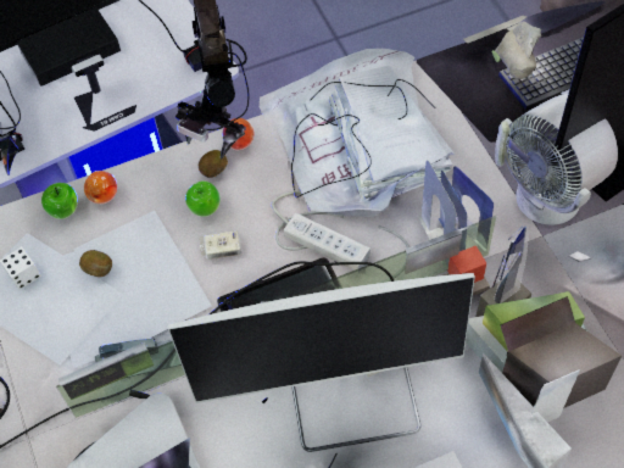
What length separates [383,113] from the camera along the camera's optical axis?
239.7 centimetres

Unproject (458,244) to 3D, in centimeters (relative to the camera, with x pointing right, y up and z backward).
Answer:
(31.1, -2.2, -214.8)

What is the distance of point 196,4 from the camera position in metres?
2.216

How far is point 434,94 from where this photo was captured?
8.347 ft

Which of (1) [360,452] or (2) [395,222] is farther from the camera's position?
(2) [395,222]

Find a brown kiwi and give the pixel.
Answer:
(102, 261)

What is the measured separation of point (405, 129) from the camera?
2.367m

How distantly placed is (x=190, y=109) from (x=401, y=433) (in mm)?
881

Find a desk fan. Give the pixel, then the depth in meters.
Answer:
[590,149], 2.095 meters

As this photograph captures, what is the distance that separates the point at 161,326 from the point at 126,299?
0.357 ft

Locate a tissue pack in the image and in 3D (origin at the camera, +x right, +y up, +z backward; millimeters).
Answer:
[212, 246], at (-225, -29, -2292)

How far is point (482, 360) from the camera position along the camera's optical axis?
2.079 m

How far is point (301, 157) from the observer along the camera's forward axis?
7.944 feet

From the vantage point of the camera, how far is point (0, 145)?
7.200 ft

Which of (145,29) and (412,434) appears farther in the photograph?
(145,29)

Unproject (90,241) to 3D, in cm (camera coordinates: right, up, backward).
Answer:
(-51.1, -1.8, -234.1)

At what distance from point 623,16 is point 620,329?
27.49 inches

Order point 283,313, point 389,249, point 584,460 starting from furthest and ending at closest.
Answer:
point 389,249, point 584,460, point 283,313

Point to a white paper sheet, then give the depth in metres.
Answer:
(179, 297), 2.252 metres

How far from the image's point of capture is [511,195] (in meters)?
2.371

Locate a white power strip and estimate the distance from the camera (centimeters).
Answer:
(305, 237), 228.9 centimeters

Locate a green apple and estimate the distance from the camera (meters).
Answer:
(201, 202), 2.311 meters

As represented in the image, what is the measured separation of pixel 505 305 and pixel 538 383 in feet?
0.546
